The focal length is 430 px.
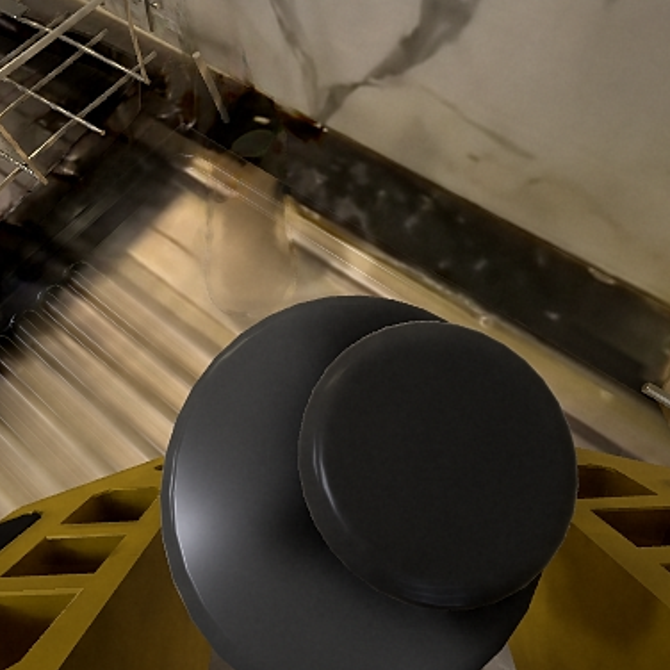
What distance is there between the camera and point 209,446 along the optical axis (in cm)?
3.6

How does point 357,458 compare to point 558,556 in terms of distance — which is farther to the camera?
point 558,556

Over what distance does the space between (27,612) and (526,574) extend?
5.3cm

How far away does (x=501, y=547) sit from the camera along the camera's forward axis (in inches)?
0.99

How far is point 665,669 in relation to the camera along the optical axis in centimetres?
4.4

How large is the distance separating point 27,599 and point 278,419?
0.037m

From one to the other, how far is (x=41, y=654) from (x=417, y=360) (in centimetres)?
4.3

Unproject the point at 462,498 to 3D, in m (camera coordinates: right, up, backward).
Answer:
(0.007, -0.009, -0.026)

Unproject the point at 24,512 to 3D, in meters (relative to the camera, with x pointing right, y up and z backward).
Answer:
(-0.047, -0.026, -0.064)

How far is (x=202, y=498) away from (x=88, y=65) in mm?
450

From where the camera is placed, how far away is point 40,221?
308 millimetres

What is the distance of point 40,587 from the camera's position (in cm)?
4.7

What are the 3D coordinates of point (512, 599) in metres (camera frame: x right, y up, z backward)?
(0.012, -0.019, -0.032)

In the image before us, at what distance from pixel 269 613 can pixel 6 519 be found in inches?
2.09

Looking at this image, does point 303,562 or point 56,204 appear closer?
point 303,562

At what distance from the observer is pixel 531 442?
0.027 m

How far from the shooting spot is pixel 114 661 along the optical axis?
47 millimetres

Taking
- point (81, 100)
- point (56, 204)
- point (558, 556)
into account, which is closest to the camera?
point (558, 556)

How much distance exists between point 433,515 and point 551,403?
0.010 m

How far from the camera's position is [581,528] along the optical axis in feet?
0.182

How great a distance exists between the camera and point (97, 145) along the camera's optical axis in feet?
1.048

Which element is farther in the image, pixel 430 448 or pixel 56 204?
pixel 56 204

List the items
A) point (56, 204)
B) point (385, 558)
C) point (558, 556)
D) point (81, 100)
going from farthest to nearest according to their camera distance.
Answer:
1. point (81, 100)
2. point (56, 204)
3. point (558, 556)
4. point (385, 558)
